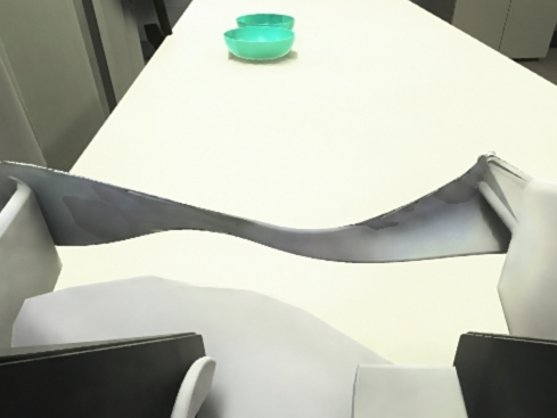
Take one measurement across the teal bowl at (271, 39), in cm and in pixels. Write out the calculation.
True span ≈ 13.8 cm
Edge pixels: (225, 42), (293, 42)
Span in the image = 293 - 225 = 68 px
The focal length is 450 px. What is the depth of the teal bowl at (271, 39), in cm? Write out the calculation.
Depth = focal length × true span / span in the image = 450 × 13.8 / 68 = 91.3 cm
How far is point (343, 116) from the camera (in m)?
0.679
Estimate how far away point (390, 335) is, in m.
0.327
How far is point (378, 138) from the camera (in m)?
0.615
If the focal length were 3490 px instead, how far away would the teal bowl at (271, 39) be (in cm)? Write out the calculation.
Depth = focal length × true span / span in the image = 3490 × 13.8 / 68 = 708.3 cm
